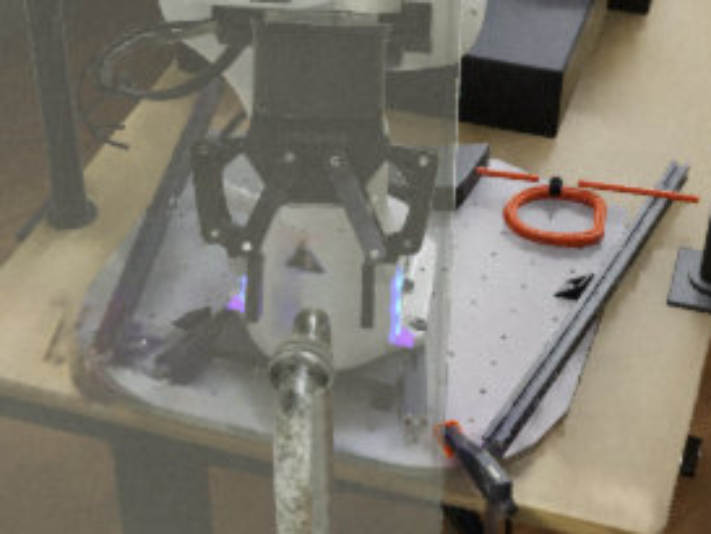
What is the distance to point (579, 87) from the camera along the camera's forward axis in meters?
1.803

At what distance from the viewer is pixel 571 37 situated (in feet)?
5.639

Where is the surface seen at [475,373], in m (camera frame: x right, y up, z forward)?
(0.109, -0.097, 1.382)

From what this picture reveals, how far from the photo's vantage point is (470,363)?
4.572 ft

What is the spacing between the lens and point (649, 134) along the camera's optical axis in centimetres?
172.4

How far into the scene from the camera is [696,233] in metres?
1.577

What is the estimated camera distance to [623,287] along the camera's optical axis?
150.4 centimetres

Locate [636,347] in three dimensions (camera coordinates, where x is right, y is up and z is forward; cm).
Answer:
(26.5, -7.6, 143.3)

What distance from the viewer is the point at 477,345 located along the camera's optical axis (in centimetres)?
141.4

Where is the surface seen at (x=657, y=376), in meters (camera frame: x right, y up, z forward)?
(0.279, -0.101, 1.401)

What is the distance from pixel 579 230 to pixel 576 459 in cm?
32.0

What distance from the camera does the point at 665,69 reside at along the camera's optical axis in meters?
1.839

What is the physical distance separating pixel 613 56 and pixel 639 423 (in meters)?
0.649

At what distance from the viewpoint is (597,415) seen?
1359 mm
